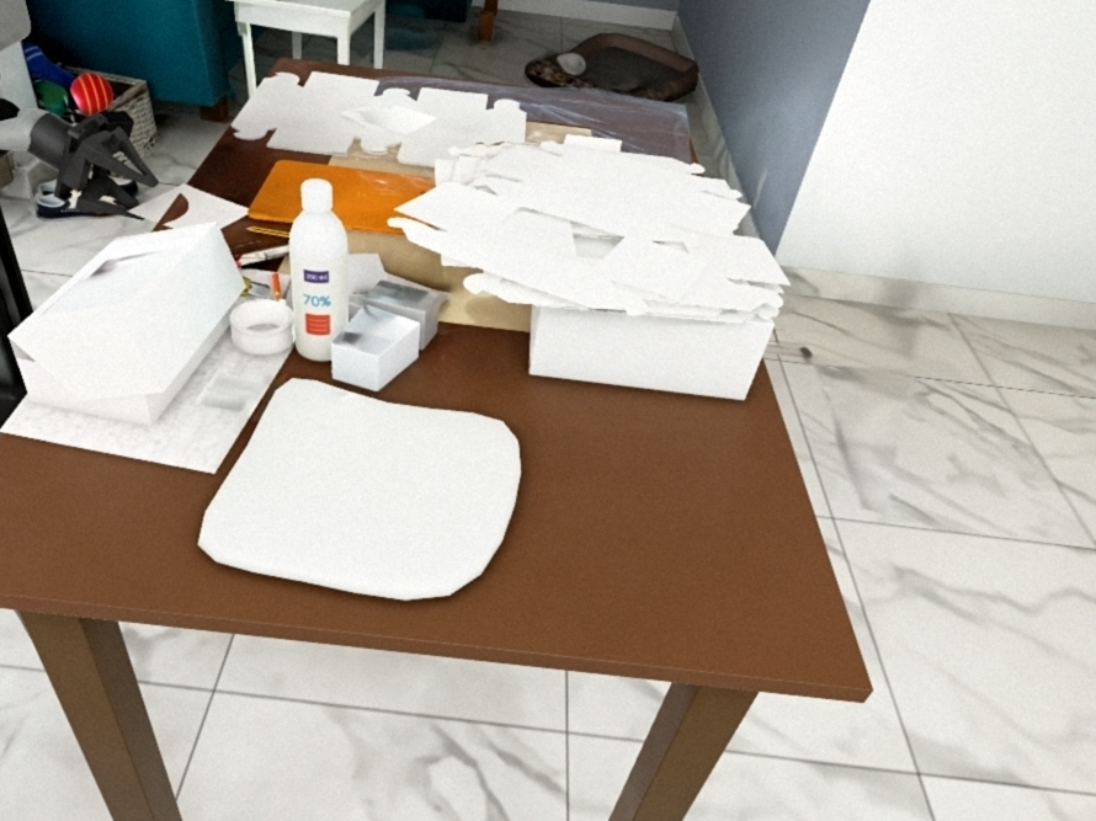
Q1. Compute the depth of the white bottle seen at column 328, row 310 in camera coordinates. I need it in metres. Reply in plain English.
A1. Close to 0.802 metres.

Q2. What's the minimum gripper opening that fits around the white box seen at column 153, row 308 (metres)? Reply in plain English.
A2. I'd say 0.143 metres.

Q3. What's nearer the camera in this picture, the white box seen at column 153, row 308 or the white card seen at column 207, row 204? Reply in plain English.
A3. The white box, it seems.

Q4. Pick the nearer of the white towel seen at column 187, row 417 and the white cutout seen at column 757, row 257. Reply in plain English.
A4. The nearer one is the white towel.

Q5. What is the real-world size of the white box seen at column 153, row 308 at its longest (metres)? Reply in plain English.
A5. That's around 0.218 metres.

